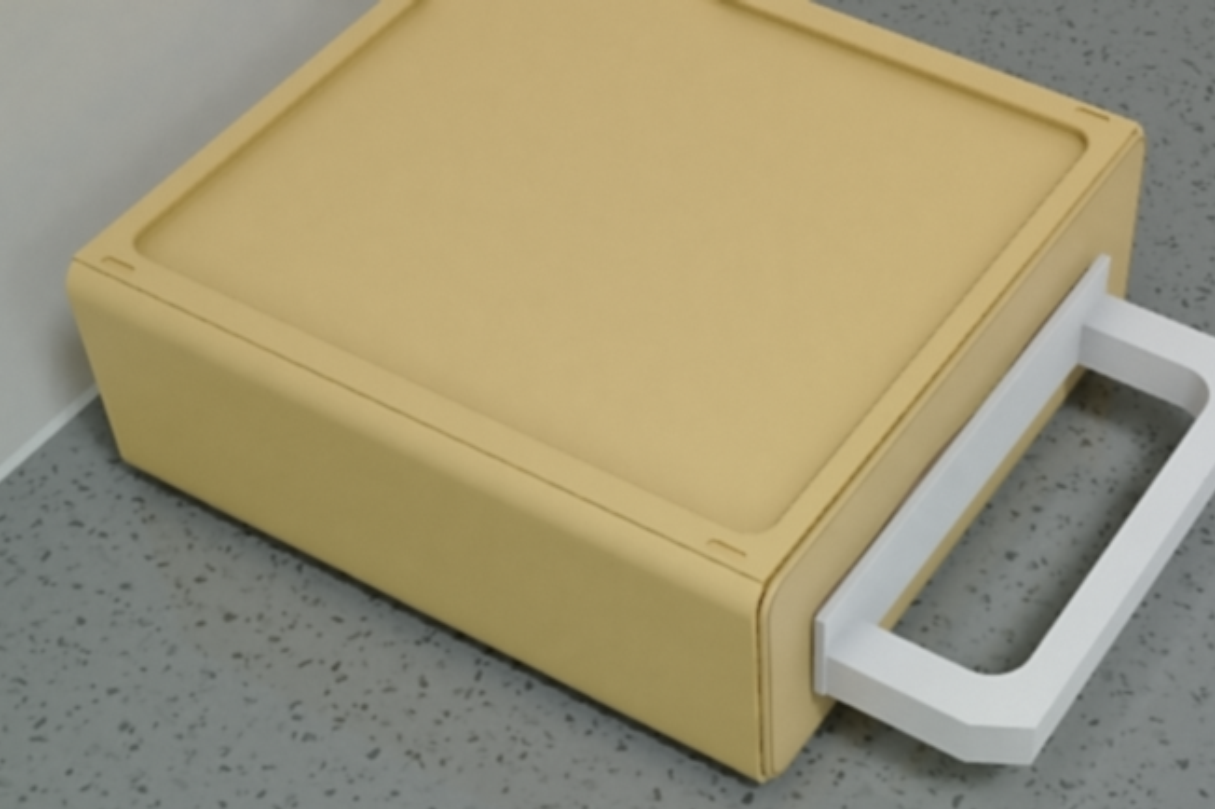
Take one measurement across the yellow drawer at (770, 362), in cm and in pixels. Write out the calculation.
Actual span ≈ 27.2 cm
Edges: (257, 103), (1166, 562)
Apparent span = √((1166 - 257)² + (562 - 103)²) = 1018 px
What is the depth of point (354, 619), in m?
0.613
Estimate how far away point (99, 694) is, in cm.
59.7
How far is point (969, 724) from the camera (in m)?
0.540
